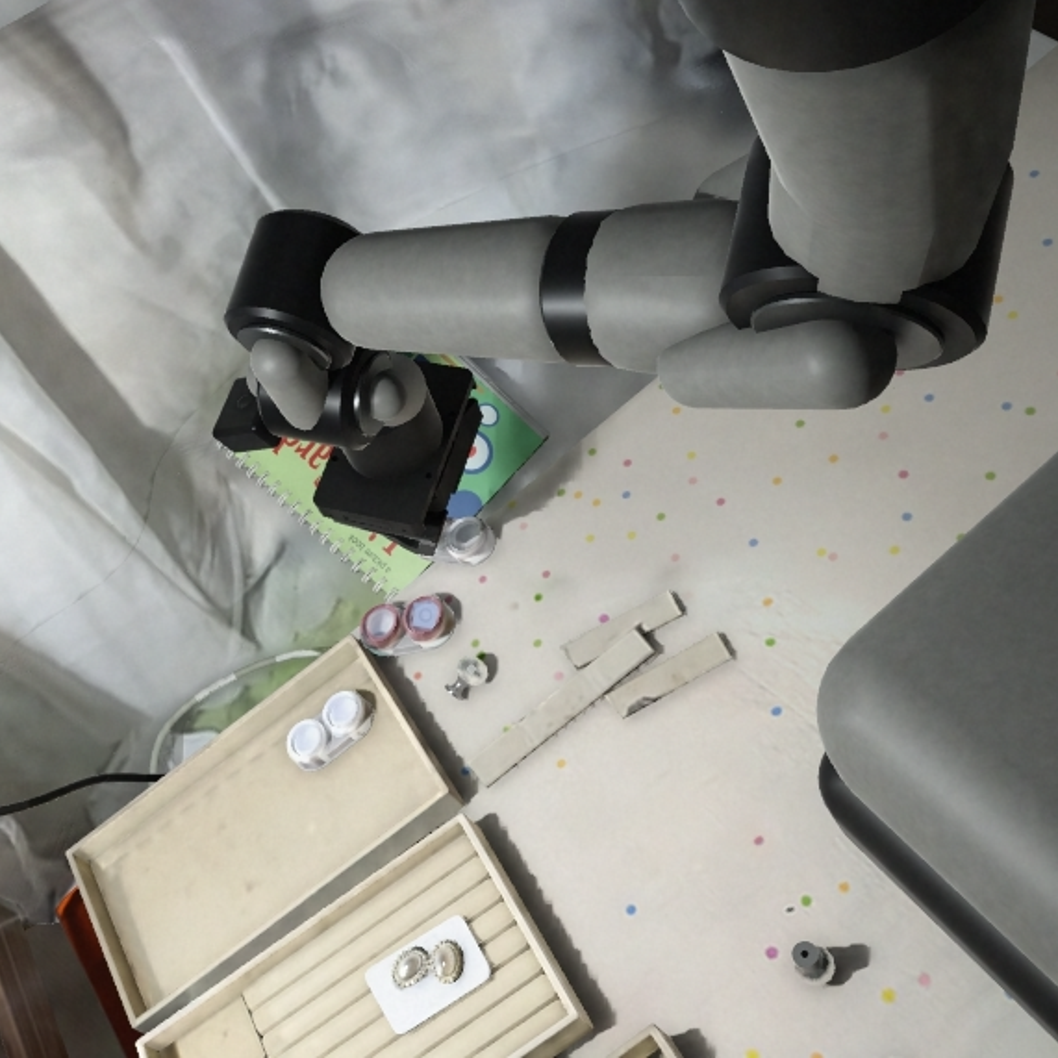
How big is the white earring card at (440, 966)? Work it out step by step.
Physical size ≈ 6.1 cm
Opposite edges: (379, 1005), (477, 944)
Size in the image = sqrt((477 - 379)^2 + (1005 - 944)^2) = 115 px
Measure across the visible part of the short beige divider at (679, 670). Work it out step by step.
Physical size ≈ 6.8 cm
Opposite edges: (615, 707), (725, 644)
Size in the image = sqrt((725 - 615)^2 + (707 - 644)^2) = 127 px
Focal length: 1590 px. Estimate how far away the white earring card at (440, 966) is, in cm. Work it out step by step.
Distance = focal length * physical size / size in the image = 1590 * 6.1 / 115 = 84.3 cm
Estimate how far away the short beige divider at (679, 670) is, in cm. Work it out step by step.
Distance = focal length * physical size / size in the image = 1590 * 6.8 / 127 = 85.1 cm
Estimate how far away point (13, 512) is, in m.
1.010
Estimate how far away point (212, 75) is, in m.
0.931
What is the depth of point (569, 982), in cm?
80.6
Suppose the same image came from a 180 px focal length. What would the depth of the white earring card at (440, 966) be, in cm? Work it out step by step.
Distance = focal length * physical size / size in the image = 180 * 6.1 / 115 = 9.5 cm
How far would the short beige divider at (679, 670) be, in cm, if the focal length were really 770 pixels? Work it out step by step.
Distance = focal length * physical size / size in the image = 770 * 6.8 / 127 = 41.2 cm
